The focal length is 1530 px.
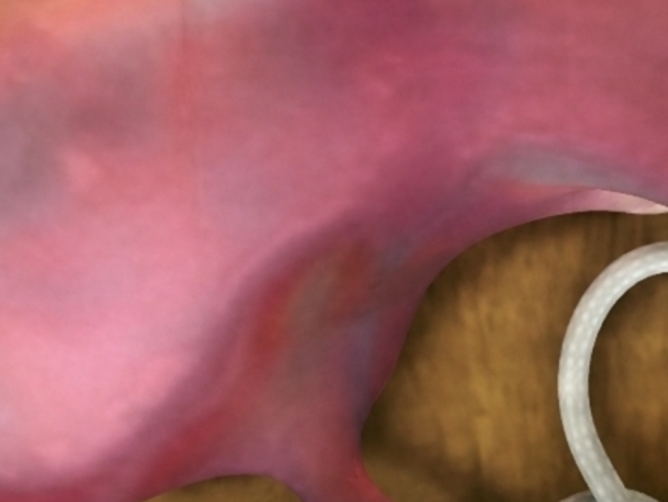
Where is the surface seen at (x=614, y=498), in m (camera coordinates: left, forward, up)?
(-0.050, 0.271, -0.044)

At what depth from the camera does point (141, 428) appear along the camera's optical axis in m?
0.249

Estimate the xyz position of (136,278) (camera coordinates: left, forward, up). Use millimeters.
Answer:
(30, 234, -4)

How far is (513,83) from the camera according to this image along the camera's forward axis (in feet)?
0.736

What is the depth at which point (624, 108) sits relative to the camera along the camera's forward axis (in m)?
0.218

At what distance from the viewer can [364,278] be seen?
0.254 meters

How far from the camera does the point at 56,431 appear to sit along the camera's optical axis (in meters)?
0.250

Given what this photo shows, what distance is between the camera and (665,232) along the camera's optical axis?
0.292 meters

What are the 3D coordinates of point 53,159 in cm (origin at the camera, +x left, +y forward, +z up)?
(4.2, 22.9, 1.4)

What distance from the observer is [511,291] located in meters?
0.298

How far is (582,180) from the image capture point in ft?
0.769

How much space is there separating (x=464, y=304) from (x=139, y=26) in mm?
102

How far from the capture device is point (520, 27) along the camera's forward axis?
22.0cm
